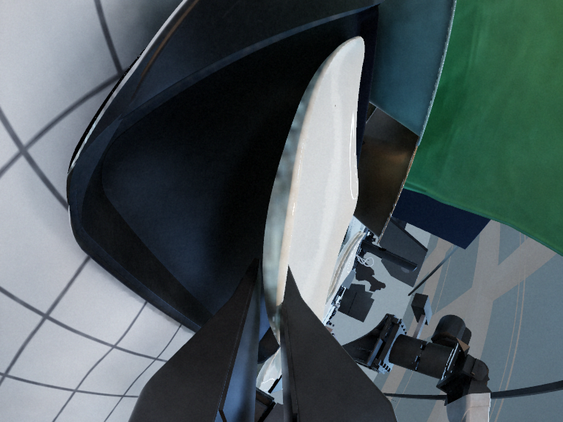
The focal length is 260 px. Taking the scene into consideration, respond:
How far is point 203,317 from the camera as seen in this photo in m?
0.162

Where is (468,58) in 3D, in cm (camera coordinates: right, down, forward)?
(38.2, -31.3, 37.5)

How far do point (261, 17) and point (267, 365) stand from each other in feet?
1.646

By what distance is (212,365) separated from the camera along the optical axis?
0.180ft

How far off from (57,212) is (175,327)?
0.116 meters

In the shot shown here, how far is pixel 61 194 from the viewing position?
6.5 cm

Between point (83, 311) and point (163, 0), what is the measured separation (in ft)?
0.413

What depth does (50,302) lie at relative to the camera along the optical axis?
2.69 inches

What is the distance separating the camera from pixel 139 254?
0.096m

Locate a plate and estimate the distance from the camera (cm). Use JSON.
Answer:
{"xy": [349, 261], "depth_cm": 85.3}

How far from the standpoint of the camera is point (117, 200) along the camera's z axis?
83 millimetres

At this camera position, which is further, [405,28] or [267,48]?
[405,28]

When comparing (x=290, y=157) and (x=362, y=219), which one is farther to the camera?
(x=362, y=219)

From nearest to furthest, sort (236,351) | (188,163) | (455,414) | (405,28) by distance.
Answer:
(236,351) → (188,163) → (405,28) → (455,414)

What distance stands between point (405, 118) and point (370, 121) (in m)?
0.116

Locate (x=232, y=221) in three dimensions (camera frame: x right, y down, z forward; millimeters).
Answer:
(-30, 7, 161)

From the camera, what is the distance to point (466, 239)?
59.68 inches

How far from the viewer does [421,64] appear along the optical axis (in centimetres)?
21.6
